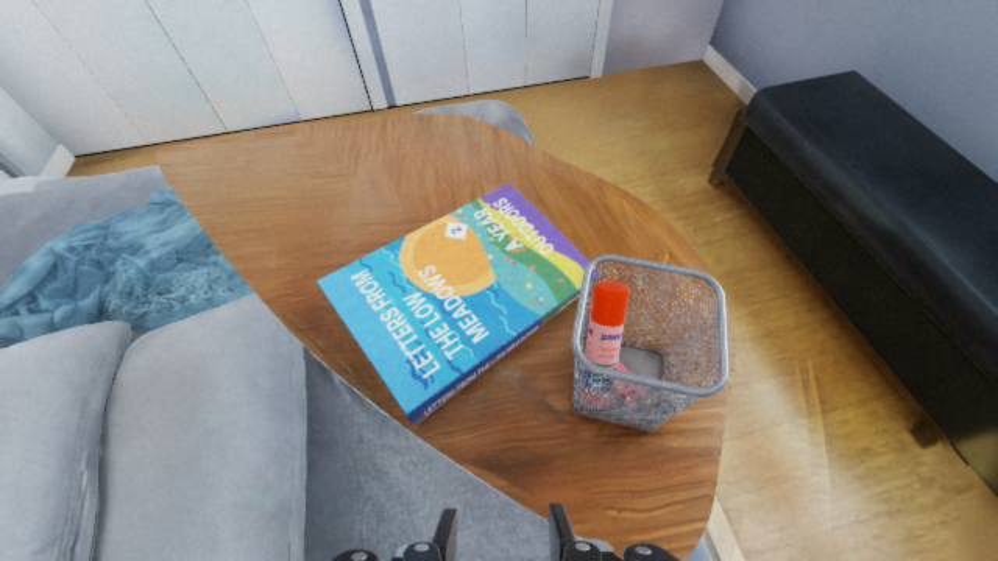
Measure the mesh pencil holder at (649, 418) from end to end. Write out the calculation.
Real size ≈ 10.3 cm
Edge pixels: (572, 332), (727, 360)
Apparent size = √((727 - 572)² + (360 - 332)²) = 158 px
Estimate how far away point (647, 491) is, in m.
0.355
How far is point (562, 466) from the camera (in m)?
0.367
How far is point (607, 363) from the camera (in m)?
0.357
